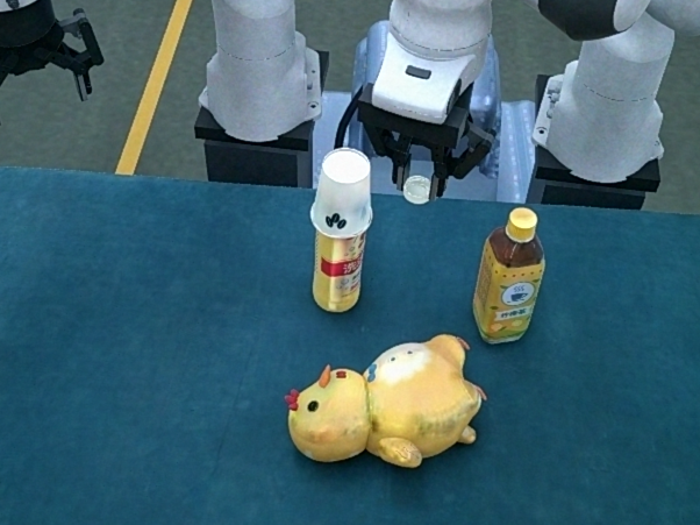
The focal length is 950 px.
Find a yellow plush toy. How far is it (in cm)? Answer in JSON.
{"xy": [407, 402], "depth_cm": 99.0}
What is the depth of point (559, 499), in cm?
102.9
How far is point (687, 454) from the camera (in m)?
1.068
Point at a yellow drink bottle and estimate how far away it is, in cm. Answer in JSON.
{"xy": [494, 303], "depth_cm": 109.8}
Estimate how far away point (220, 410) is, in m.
1.100
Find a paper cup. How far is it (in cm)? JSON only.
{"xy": [348, 187], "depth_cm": 103.1}
